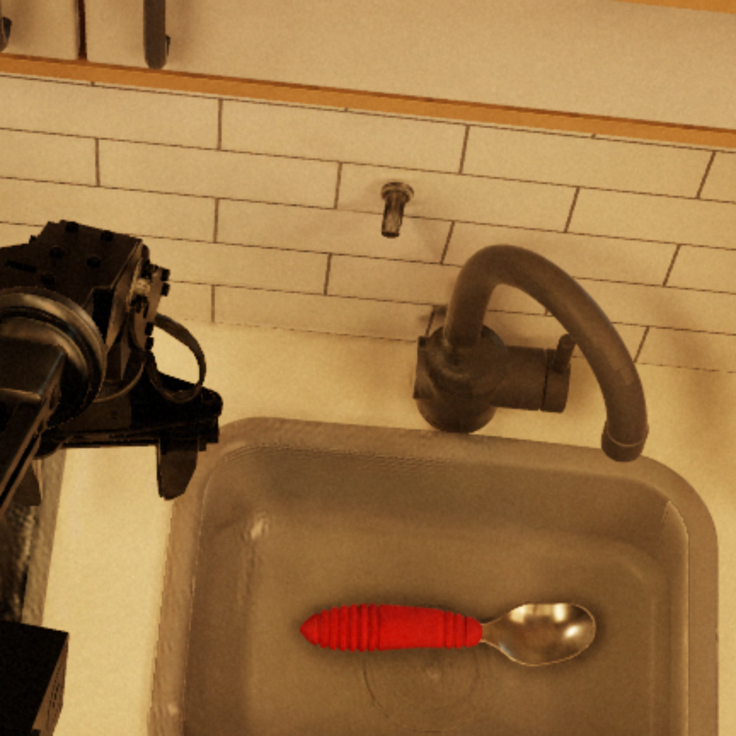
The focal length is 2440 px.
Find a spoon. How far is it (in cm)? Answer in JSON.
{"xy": [387, 627], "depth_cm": 111.9}
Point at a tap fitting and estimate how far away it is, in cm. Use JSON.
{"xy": [559, 377], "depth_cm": 109.0}
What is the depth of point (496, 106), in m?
0.85
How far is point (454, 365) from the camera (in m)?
1.08
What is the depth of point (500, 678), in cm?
113.3
